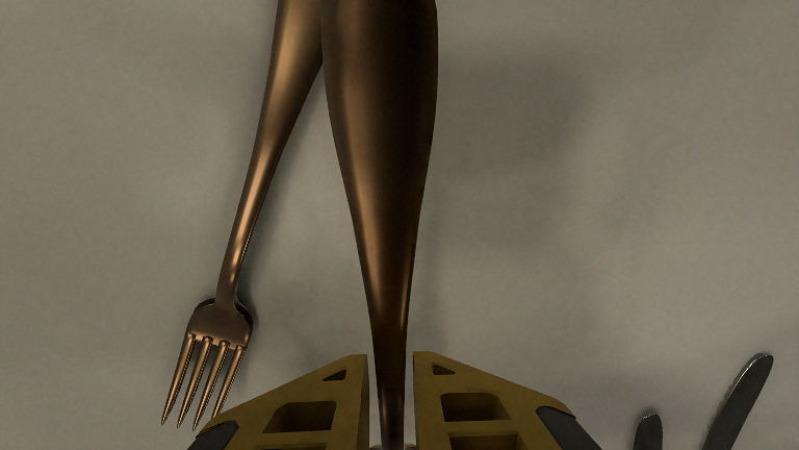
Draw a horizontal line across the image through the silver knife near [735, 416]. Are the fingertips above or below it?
The fingertips appear above the silver knife near [735, 416] in the image.

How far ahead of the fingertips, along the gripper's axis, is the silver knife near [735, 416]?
It's 0.069 metres.

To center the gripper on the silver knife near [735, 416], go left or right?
Pretty sure it's right.

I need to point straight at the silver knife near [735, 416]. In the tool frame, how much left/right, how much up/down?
You'd move 0.194 metres to the right and 0.118 metres down.

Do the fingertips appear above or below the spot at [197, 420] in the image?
In the image, the fingertips are above the spot at [197, 420].

